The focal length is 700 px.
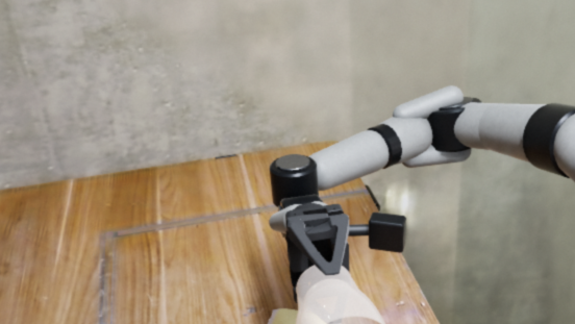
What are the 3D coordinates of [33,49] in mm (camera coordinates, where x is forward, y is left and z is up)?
(1312, 464, 206)

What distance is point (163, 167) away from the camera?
4.782 ft

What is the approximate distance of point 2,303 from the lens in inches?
43.89

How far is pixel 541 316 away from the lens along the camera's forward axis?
1.887 metres

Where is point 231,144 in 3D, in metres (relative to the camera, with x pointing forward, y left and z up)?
(1.472, 0.116, 0.037)

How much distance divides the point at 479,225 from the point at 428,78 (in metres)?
0.433

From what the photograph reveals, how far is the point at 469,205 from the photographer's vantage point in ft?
5.454

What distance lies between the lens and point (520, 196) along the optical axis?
1.678 meters

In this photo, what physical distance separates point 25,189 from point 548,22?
1.137 metres

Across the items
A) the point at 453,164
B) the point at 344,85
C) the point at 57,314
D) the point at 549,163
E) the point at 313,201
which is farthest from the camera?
the point at 453,164

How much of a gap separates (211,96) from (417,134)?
1.740 feet

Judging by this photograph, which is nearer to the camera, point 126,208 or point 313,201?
point 313,201

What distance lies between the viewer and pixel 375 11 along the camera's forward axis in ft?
4.573

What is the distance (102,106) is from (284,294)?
56.3cm

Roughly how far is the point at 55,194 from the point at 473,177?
0.923 meters

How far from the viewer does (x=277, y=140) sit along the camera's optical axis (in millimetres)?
1487

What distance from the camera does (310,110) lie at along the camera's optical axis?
146.9cm

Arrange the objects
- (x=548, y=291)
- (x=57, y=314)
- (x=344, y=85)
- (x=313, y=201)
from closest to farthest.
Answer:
(x=313, y=201)
(x=57, y=314)
(x=344, y=85)
(x=548, y=291)

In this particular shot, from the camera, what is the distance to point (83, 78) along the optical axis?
135.3 centimetres

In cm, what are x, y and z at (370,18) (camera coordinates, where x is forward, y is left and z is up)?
(139.8, -16.6, 28.8)

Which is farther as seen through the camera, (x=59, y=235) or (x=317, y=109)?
(x=317, y=109)

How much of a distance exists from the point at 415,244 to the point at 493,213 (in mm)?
208

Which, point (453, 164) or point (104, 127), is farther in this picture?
point (453, 164)
